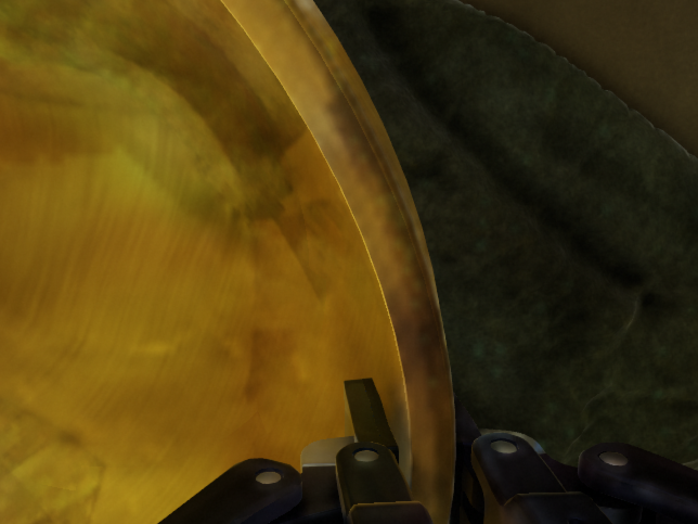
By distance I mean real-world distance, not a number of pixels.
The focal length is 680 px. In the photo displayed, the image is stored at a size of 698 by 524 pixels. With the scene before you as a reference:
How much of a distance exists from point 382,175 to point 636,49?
31.7 centimetres

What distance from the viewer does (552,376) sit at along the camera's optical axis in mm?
324

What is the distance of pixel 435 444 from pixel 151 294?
0.172m

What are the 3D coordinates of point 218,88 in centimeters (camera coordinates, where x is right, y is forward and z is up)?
(-3.9, 20.4, 5.2)

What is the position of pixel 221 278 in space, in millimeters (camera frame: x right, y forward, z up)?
(-48, 250, -6)

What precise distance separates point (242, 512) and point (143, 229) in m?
0.167

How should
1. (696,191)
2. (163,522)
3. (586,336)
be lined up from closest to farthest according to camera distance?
(163,522) < (586,336) < (696,191)

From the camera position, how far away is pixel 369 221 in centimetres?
10.3

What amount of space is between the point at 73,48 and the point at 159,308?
10.0 centimetres

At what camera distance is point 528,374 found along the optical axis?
1.074ft

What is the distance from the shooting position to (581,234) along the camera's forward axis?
0.339m

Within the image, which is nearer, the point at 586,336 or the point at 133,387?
the point at 133,387

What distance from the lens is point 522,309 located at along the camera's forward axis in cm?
32.4

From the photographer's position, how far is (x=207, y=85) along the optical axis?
0.678 feet

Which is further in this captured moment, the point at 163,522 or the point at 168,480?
the point at 168,480

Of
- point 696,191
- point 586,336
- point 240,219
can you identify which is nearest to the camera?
point 240,219

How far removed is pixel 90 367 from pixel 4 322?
0.040 meters

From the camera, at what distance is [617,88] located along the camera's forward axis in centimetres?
37.0

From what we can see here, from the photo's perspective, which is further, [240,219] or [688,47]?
[688,47]

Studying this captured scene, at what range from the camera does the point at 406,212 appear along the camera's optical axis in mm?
104

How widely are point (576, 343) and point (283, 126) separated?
7.91 inches

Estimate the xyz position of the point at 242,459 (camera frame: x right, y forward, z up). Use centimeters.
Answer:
(-3.9, 24.1, -7.2)

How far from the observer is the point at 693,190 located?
13.76 inches
